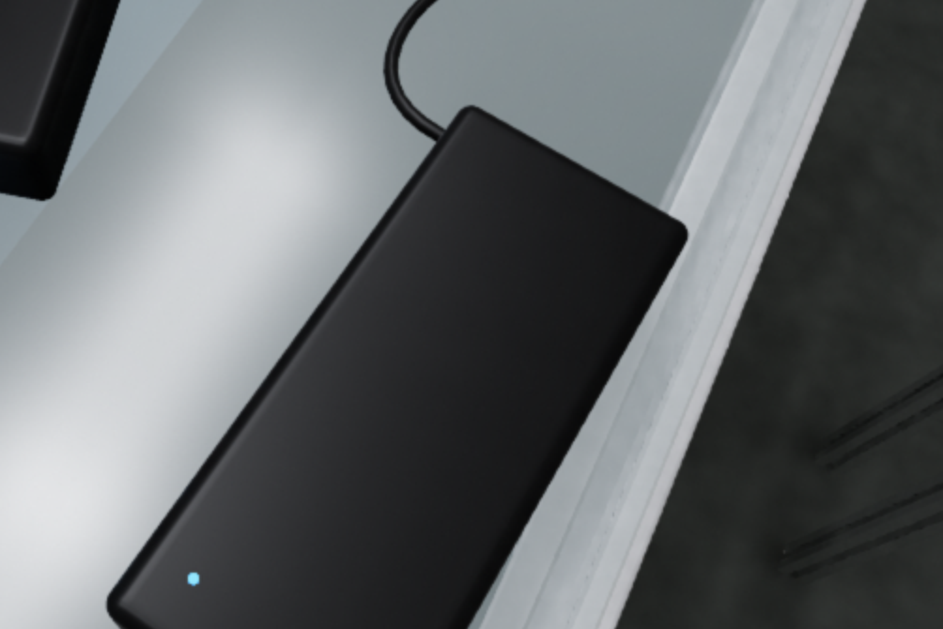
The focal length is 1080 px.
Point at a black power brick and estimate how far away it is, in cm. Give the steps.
Position in the image: (371, 398)
Endpoints: (272, 370), (531, 516)
Span in the image = sqrt((531 - 272)**2 + (516 - 370)**2) = 297 px
Real span ~ 6.4 cm
Depth = focal length * real span / span in the image = 1080 * 6.4 / 297 = 23.3 cm
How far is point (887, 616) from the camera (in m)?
1.052
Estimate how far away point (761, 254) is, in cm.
30.7
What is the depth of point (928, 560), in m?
1.078
